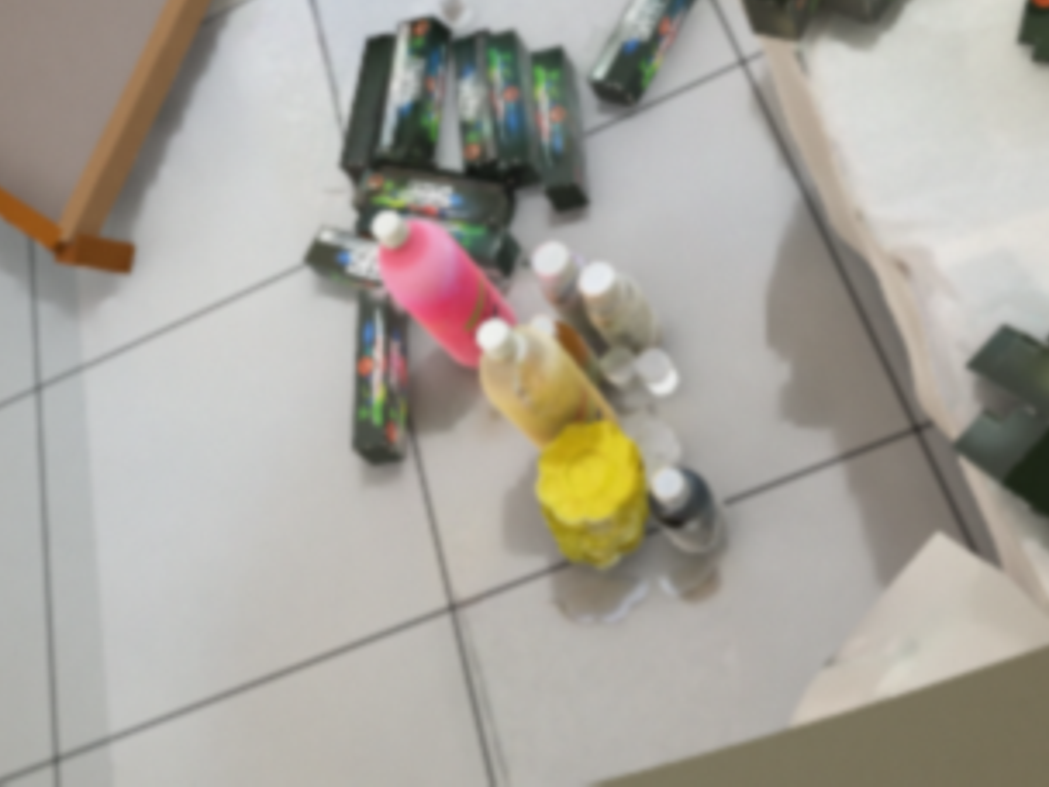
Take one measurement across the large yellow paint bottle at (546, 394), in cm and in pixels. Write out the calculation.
True span ~ 6.6 cm
Edge pixels: (514, 423), (578, 366)
Span in the image = sqrt((578 - 514)**2 + (423 - 366)**2) = 86 px
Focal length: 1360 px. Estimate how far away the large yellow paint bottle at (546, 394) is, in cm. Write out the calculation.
Depth = focal length * true span / span in the image = 1360 * 6.6 / 86 = 104.4 cm
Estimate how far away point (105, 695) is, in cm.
124.0
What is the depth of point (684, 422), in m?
1.120
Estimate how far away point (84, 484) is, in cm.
136.6
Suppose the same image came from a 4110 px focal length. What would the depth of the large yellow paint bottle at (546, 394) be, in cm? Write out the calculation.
Depth = focal length * true span / span in the image = 4110 * 6.6 / 86 = 315.4 cm
